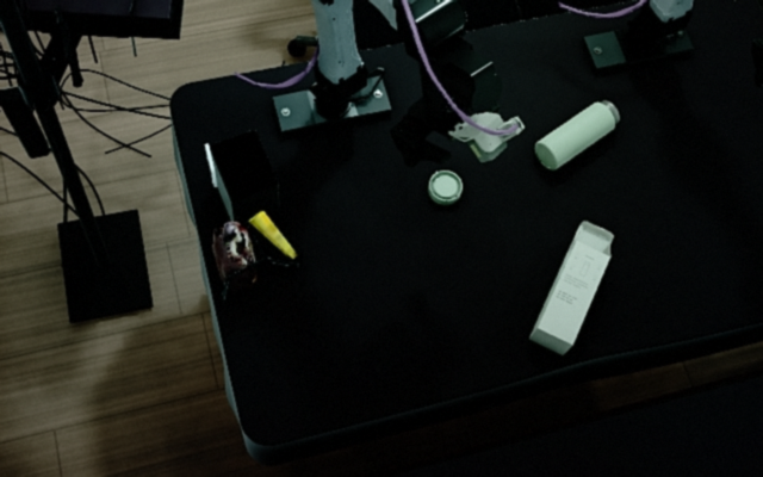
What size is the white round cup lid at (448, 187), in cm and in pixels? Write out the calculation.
Physical span ≈ 6.2 cm
Opposite edges: (428, 187), (462, 187)
Apparent span = 462 − 428 = 34 px
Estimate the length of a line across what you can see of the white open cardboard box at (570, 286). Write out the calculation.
Physical span ≈ 6.9 cm
Opposite edges: (555, 280), (593, 296)
Apparent span = √((593 − 555)² + (296 − 280)²) = 41 px
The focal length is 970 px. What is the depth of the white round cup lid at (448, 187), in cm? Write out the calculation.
Distance = focal length × physical span / apparent span = 970 × 6.2 / 34 = 176.9 cm
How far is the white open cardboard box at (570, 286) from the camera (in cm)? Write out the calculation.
Distance = focal length × physical span / apparent span = 970 × 6.9 / 41 = 163.2 cm
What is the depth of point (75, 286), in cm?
238.3
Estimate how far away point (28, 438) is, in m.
2.256
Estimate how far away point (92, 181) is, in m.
2.513
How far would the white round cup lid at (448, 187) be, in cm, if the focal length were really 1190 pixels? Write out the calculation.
Distance = focal length × physical span / apparent span = 1190 × 6.2 / 34 = 217.0 cm
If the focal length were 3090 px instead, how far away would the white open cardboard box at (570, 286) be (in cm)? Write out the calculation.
Distance = focal length × physical span / apparent span = 3090 × 6.9 / 41 = 520.0 cm
